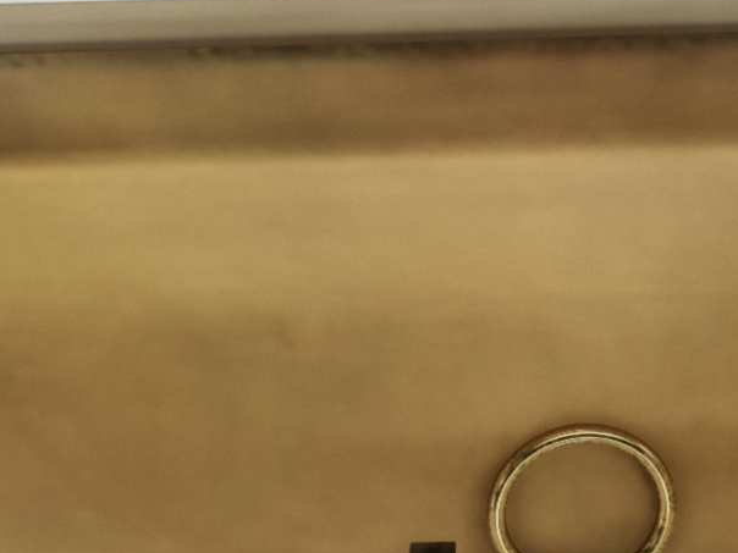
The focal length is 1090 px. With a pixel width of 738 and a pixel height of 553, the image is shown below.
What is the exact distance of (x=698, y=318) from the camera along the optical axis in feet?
0.63

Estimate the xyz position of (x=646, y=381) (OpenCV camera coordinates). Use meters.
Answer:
(0.051, 0.019, 0.196)

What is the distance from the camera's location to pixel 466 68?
17.7 centimetres

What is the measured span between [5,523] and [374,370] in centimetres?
7.6

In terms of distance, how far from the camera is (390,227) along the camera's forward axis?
0.19 metres

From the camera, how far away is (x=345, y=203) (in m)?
0.19

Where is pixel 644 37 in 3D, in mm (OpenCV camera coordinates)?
(44, -38, 173)

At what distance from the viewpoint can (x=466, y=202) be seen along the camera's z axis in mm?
186

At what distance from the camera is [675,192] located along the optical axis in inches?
7.23

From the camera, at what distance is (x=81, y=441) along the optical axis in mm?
202

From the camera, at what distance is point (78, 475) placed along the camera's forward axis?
204 millimetres

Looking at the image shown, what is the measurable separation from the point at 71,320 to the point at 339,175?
5.4cm

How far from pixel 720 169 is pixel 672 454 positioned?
5.5 centimetres

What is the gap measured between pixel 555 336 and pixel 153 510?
83mm

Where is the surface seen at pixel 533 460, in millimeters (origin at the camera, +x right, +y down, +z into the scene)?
(30, 34, 198)

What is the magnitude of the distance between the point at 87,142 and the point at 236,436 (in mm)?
58

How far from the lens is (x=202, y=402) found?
0.655 feet
